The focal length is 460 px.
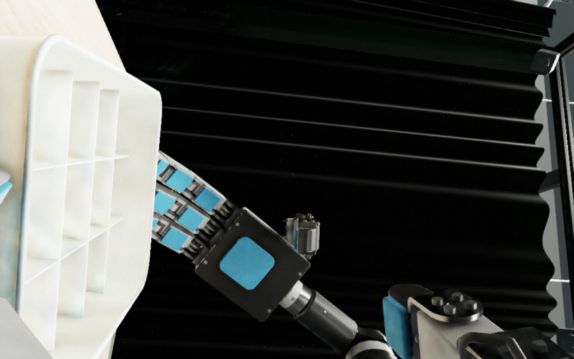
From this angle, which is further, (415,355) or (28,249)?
(28,249)

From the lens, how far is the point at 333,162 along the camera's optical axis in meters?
1.84

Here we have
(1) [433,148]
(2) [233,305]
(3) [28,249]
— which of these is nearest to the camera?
(3) [28,249]

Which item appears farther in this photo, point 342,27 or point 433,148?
point 433,148

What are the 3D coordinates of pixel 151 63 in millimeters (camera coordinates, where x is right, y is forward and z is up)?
(-549, 1846, 467)

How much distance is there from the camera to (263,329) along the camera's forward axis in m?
1.65

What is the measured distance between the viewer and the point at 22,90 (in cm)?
18.3

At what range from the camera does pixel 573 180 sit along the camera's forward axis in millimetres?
1631

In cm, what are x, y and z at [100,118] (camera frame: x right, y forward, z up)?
(-16.6, 40.8, 5.5)

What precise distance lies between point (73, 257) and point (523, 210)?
188.1cm

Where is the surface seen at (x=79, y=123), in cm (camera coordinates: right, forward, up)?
(-15.9, 35.2, 4.3)

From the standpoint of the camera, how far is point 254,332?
162.7 centimetres

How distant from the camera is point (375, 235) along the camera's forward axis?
179.5 cm

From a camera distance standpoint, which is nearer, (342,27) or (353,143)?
(342,27)

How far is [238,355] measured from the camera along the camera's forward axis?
1.64 m

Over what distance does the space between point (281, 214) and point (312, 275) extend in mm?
262

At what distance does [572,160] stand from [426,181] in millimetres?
519

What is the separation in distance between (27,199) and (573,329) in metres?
1.59

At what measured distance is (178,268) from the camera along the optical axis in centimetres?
163.6

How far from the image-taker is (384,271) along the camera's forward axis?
5.823 ft

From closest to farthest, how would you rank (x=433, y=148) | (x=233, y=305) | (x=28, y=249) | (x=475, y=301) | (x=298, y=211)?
(x=475, y=301)
(x=28, y=249)
(x=233, y=305)
(x=298, y=211)
(x=433, y=148)

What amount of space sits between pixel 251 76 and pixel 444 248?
1040mm

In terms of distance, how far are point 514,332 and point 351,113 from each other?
1799mm
